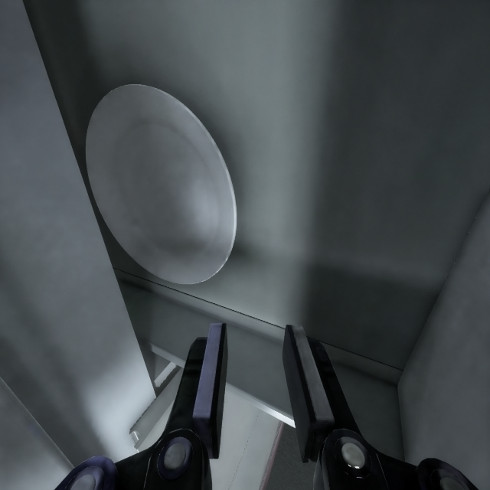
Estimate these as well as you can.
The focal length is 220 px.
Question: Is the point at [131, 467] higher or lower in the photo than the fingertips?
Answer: Lower.

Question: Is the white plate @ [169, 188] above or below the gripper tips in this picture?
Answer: Above.

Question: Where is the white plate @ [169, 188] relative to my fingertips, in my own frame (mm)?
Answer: Left 80 millimeters; up 40 millimeters; forward 151 millimeters.

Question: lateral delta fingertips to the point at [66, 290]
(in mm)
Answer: Left 116 millimeters.

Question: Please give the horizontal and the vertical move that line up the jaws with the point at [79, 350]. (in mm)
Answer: Left 118 millimeters; down 50 millimeters.

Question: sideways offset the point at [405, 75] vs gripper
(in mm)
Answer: Right 80 millimeters.

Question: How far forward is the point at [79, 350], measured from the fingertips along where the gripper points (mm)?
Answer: Roughly 37 millimeters.

